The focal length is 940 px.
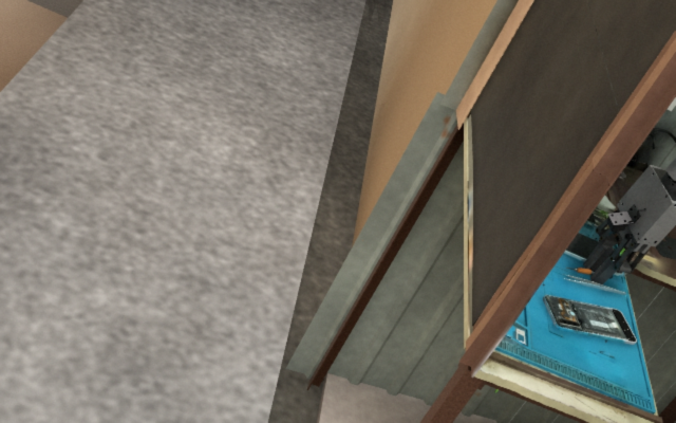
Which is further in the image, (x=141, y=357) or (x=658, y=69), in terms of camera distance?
(x=141, y=357)

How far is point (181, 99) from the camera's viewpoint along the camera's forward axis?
3269 millimetres

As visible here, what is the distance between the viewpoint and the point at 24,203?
256.0 cm

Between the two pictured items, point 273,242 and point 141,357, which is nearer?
point 141,357

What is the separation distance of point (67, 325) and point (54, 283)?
0.140 meters

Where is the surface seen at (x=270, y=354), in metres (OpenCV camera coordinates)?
(-0.174, 0.372, 2.450)

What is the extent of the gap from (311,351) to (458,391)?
3.678ft

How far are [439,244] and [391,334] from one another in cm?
32.1

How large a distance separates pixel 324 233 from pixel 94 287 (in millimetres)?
843

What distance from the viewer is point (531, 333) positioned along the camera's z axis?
4.700 ft

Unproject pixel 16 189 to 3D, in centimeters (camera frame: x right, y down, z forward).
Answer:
(-88.3, -5.9, 258.9)

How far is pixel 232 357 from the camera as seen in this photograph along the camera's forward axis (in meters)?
2.401

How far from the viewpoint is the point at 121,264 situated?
252.2cm

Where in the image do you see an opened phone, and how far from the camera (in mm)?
[601,322], 1523 mm

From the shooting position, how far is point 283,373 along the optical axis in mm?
2463

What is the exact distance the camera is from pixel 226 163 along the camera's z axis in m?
3.073

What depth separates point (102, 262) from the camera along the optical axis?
250.0cm

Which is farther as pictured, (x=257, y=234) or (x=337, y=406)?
(x=257, y=234)
